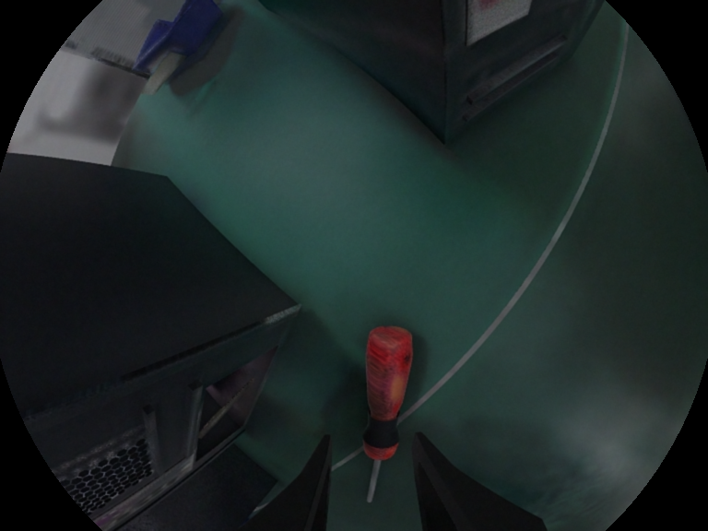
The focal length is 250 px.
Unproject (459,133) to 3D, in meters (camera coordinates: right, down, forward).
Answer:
(0.070, -0.087, 0.140)

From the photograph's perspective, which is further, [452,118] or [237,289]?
[237,289]

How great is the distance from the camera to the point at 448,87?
82mm

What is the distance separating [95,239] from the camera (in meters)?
0.09

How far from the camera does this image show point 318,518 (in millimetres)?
66

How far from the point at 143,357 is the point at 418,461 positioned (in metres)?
0.12

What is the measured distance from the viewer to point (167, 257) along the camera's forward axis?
5.02 inches

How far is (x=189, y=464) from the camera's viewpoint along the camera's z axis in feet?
0.42

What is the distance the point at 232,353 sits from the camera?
12.2 cm

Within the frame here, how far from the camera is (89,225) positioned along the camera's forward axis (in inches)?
3.60

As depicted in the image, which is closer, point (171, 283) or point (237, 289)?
point (171, 283)

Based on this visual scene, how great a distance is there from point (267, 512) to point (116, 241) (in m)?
0.16

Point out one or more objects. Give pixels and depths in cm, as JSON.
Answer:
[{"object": "blue parts bin", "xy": [194, 29], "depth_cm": 18.7}, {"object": "red screwdriver", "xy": [384, 373], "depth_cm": 13.8}]

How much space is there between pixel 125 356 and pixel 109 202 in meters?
0.14

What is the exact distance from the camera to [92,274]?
0.245ft

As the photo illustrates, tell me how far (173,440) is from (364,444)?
131mm

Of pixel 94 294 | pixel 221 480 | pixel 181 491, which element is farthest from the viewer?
pixel 221 480

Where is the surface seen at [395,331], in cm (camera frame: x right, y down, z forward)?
(2.5, 4.0, 15.0)
